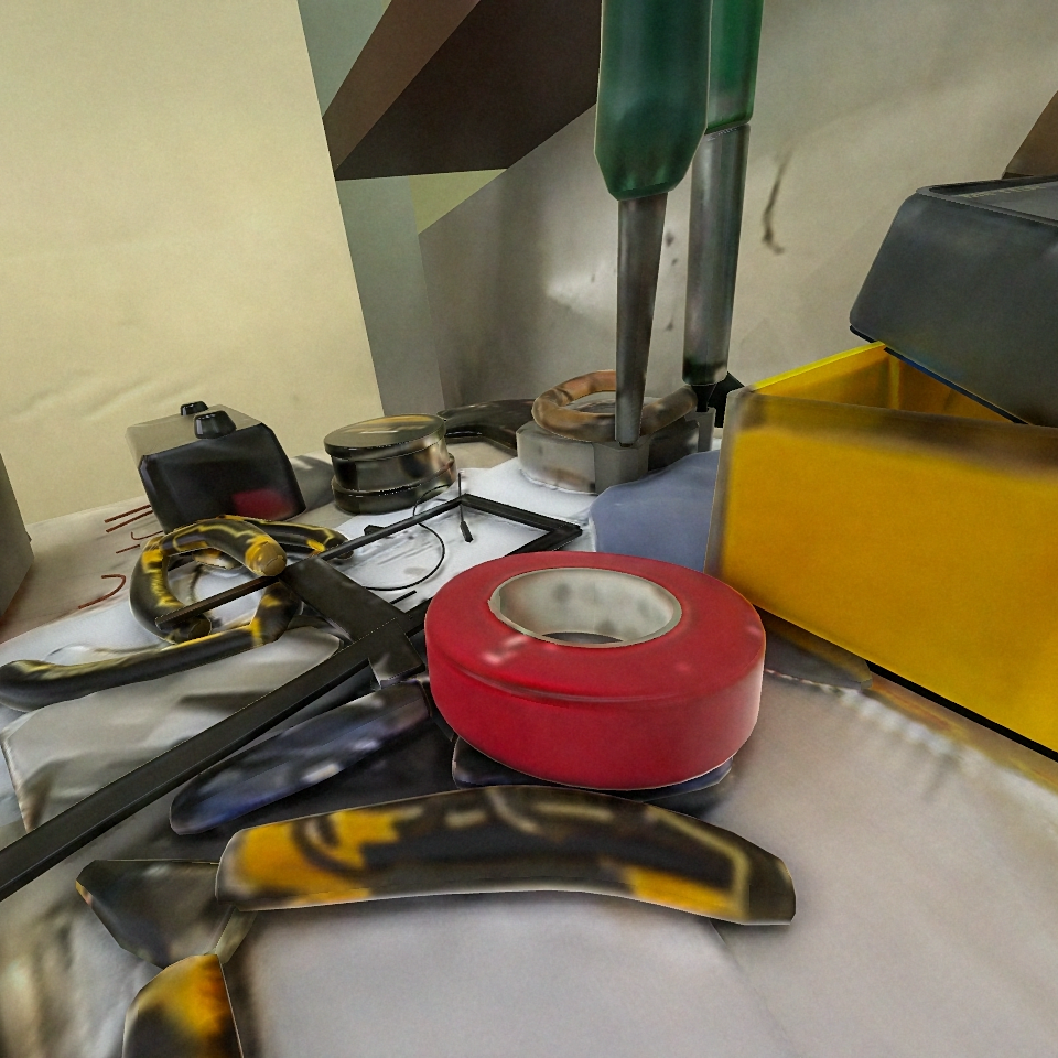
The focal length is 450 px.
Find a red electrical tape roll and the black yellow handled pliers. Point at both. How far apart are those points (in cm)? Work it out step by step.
Red electrical tape roll: at (494, 623), depth ≈ 9.8 cm
Black yellow handled pliers: at (251, 551), depth ≈ 16.2 cm
Gap across the image ≈ 8.4 cm
Depth gap = 16.2 − 9.8 = 6.4 cm
Distance = √(gap across the image² + depth gap²) = √(8.4² + 6.4²) = 10.6 cm
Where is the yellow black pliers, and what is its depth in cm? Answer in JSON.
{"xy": [564, 852], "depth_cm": 7.2}
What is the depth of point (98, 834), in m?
0.08
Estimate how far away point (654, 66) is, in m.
0.11
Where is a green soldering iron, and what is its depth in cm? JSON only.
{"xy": [636, 125], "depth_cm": 11.5}
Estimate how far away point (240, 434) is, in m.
0.23
